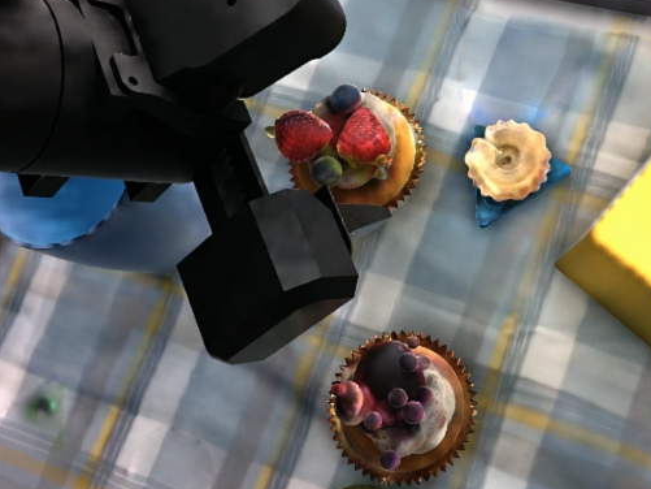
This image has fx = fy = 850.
(1) What's the depth to the strawberry cupcake at 363,152? Give it in inches. Digits only.
Solution: 15.0
(2) which is deeper pixel 603,243 or pixel 116,295
Solution: pixel 116,295
(3) Can you estimate how far the round scalloped pastry at 523,154 is from the strawberry cupcake at 363,152? Give it in inches. Digits only.
Solution: 3.3
